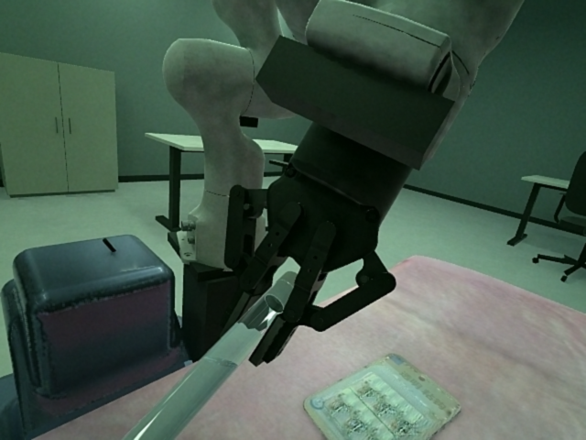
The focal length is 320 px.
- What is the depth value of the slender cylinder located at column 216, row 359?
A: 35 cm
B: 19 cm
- B: 19 cm
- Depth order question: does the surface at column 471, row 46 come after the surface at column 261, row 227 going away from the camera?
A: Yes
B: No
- B: No
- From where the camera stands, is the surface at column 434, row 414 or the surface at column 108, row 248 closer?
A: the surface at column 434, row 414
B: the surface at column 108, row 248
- A: the surface at column 434, row 414
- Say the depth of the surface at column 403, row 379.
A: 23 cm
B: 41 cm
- B: 41 cm
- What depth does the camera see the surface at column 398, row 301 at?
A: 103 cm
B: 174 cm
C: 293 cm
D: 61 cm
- D: 61 cm
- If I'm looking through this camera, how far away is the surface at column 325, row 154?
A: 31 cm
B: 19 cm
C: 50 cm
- B: 19 cm
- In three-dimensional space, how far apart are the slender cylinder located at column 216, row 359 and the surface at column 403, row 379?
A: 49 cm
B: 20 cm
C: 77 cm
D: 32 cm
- D: 32 cm
